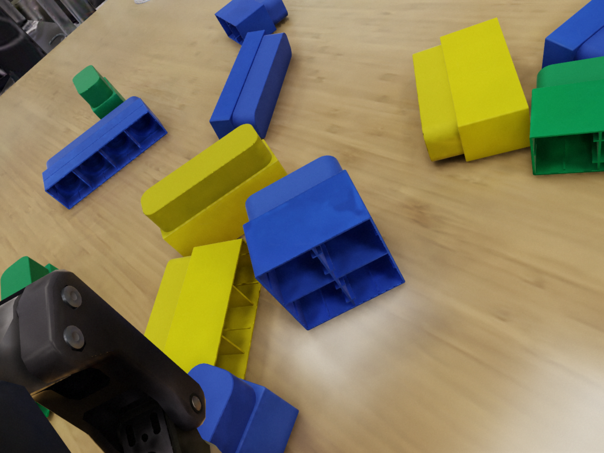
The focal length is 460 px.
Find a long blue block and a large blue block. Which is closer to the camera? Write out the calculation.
Long blue block: pixel (112, 159), depth ≈ 47.9 cm
Large blue block: pixel (329, 229), depth ≈ 22.1 cm
Depths: 22.1 < 47.9
Closer: large blue block
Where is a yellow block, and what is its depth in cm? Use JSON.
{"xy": [469, 88], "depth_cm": 28.2}
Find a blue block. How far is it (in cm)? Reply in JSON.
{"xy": [101, 128], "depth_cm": 47.5}
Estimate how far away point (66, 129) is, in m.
0.59
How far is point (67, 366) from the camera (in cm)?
9.3
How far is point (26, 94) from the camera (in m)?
0.75
